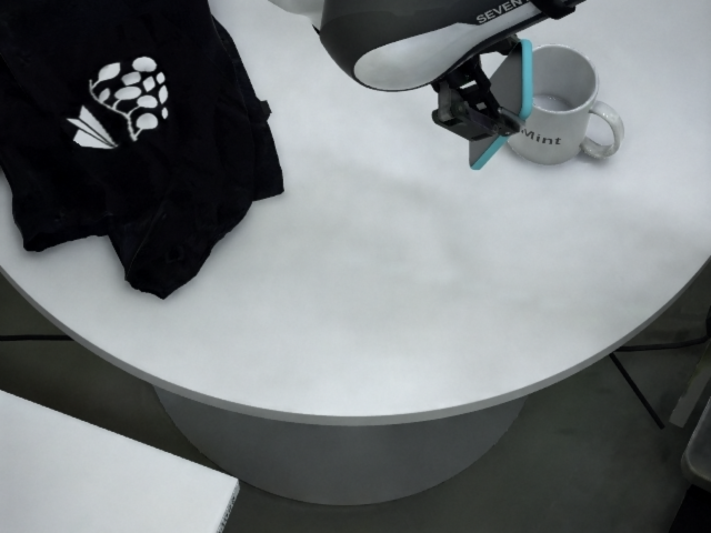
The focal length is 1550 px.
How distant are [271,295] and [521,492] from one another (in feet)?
2.674

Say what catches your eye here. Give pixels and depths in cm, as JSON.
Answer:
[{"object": "white mug", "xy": [546, 139], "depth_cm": 154.0}]

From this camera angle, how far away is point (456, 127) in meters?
1.248

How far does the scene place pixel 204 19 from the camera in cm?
161.5

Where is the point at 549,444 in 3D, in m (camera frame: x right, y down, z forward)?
(0.279, 0.257, 2.234)

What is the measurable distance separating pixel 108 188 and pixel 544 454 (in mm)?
939

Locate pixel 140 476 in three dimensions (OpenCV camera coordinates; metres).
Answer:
(-0.198, 0.194, 1.425)

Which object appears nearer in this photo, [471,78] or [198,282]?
[471,78]

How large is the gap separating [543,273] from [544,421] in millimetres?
762

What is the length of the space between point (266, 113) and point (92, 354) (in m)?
0.796

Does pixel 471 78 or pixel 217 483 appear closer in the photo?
pixel 471 78

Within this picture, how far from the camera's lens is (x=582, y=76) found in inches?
61.15

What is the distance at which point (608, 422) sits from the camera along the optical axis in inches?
88.66

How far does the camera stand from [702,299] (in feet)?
7.698

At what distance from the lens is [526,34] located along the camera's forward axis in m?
1.657

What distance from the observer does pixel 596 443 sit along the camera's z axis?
2237 millimetres

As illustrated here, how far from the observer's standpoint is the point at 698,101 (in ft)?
5.323

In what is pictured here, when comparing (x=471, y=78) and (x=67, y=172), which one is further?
(x=67, y=172)
